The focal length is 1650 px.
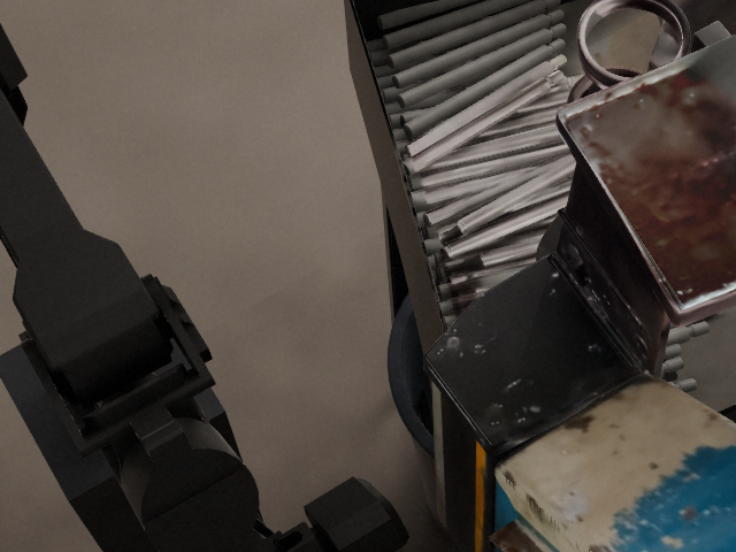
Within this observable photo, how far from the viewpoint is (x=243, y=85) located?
7.979ft

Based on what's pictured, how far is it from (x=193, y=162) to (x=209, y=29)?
22.9 cm

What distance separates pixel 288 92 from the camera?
2424mm

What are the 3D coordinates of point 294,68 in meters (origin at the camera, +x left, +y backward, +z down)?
(0.108, -2.441, -0.307)

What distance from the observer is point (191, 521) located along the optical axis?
30.84 inches

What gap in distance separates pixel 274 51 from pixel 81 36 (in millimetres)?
295

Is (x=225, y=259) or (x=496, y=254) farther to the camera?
(x=225, y=259)

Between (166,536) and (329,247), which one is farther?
(329,247)

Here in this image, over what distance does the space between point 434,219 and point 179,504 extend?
0.571 meters

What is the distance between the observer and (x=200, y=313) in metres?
2.277

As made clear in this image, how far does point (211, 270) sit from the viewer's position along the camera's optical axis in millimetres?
2304

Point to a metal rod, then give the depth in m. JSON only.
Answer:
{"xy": [488, 260], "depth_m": 1.300}

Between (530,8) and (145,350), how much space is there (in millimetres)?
713

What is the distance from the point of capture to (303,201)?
7.693 ft

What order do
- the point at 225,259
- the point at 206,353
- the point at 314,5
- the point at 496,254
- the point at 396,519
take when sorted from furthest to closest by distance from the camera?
1. the point at 314,5
2. the point at 225,259
3. the point at 496,254
4. the point at 396,519
5. the point at 206,353

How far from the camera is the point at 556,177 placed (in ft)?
4.340

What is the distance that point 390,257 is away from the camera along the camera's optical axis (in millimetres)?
1815

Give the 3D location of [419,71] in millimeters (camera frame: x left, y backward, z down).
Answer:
(-43, -1396, -173)
